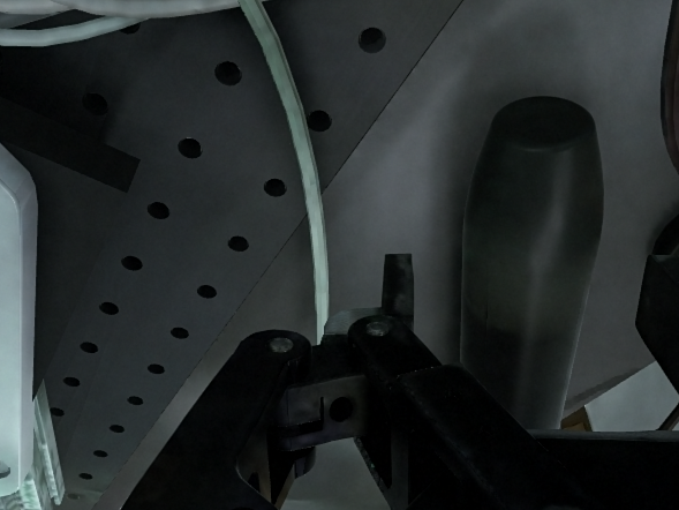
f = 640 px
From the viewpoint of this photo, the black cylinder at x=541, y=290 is 7 inches away.
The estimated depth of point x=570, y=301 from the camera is 7 inches.
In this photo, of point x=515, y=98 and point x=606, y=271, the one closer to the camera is point x=515, y=98.
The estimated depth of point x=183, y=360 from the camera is 9 inches.
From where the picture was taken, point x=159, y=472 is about 3 inches away.
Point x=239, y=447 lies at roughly 4 inches from the camera.
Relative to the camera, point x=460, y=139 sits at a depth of 7 inches.
